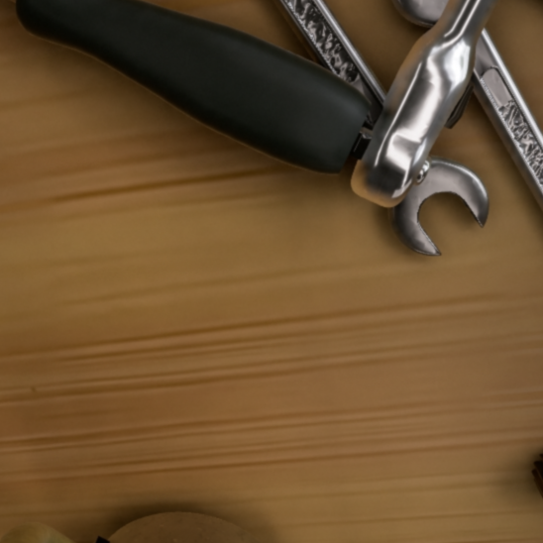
Input: What's the as-the-crow-flies distance from the point at (131,193) to the dark handled driver @ (262,93)? Reply in plain English.
Output: A straight line from the point at (131,193) to the dark handled driver @ (262,93) would be 57 millimetres long.
Input: how far apart the point at (485,89) and the point at (293,527)
Reply in plain English.
Output: Between the point at (485,89) and the point at (293,527), the distance is 157 millimetres.
Input: Work out how far the dark handled driver @ (262,93) is from the camera's viewpoint. Reply in plain English.
Output: Measured from the camera, the dark handled driver @ (262,93) is 138 millimetres away.
Input: distance from camera to the point at (539,458)? Reply in plain English.
Output: Relative to the camera, the point at (539,458) sits at a depth of 199 millimetres.
Input: Which is closer to the camera if you compare the point at (216,267) and the point at (293,527)? Reply in plain English.
Output: The point at (216,267) and the point at (293,527) differ in depth, and the closer of them is the point at (216,267).
Input: Identify whichever of the point at (131,193) and the point at (457,36) lies farther from the camera. Reply in plain English.
Output: Comparing the point at (457,36) and the point at (131,193), the more distant object is the point at (131,193).
